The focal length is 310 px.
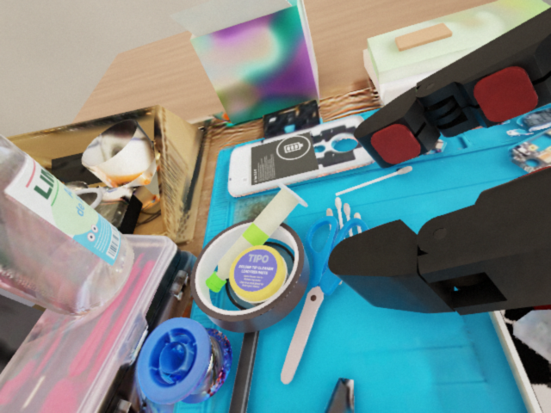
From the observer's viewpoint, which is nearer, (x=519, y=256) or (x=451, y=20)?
(x=519, y=256)

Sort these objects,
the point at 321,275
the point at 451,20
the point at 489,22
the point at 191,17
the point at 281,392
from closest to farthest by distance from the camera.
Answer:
1. the point at 281,392
2. the point at 321,275
3. the point at 191,17
4. the point at 489,22
5. the point at 451,20

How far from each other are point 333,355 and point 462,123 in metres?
0.186

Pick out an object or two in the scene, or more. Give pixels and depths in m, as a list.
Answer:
- blue solder spool [207, 359]: 0.200 m
- dark tape roll [227, 239]: 0.273 m
- white phone housing [250, 170]: 0.329 m
- blue handled scissors [322, 281]: 0.230 m

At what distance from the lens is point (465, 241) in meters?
0.127

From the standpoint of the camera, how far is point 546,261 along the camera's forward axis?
11.0 cm

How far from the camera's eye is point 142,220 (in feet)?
1.136

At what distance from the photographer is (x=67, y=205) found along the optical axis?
19.7 cm

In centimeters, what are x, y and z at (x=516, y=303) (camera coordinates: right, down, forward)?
(10.3, 4.1, 13.2)

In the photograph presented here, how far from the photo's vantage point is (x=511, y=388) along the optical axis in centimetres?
17.1

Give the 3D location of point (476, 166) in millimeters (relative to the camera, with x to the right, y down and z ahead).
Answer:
(170, -34, 262)

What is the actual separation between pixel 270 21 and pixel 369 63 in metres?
0.131

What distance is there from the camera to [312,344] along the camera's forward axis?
0.215 metres

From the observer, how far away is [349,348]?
0.207m

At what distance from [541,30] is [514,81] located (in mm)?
28

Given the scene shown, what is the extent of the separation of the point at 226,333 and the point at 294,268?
7.5 centimetres

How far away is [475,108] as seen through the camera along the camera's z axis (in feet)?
0.673

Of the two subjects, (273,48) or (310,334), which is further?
(273,48)
